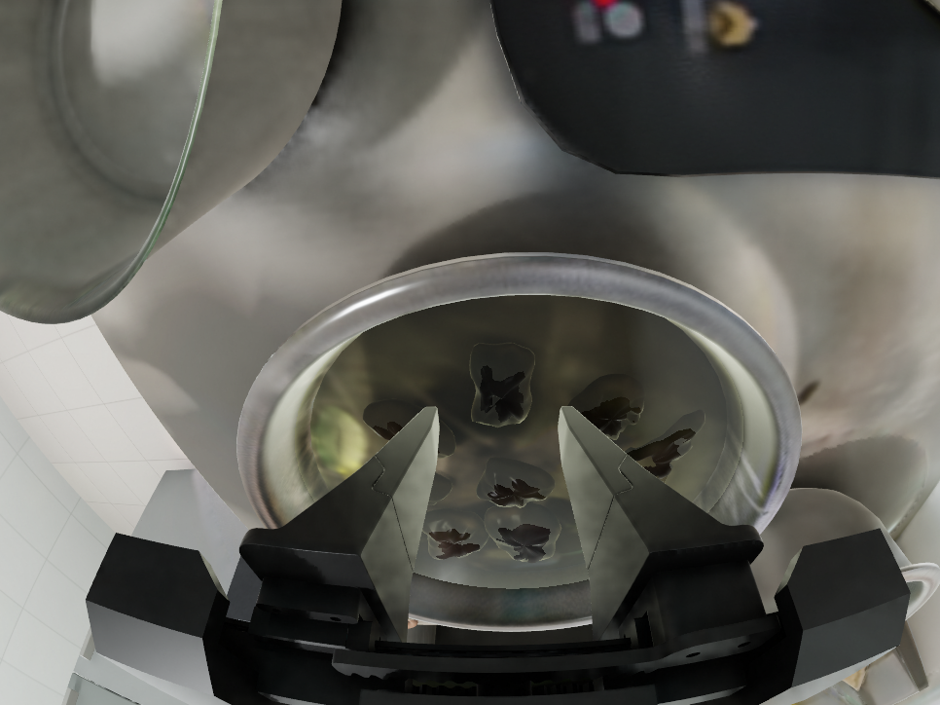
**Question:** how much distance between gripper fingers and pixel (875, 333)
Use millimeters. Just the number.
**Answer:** 208

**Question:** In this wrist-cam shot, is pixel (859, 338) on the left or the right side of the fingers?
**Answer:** right

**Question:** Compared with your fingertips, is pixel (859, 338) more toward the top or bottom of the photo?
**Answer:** top

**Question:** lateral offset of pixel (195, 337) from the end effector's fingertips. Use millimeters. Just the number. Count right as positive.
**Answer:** -149

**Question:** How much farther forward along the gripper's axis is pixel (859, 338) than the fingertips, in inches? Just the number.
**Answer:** 2

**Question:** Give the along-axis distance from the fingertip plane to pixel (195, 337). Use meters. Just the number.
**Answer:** 0.05

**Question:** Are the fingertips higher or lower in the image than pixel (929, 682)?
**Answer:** higher

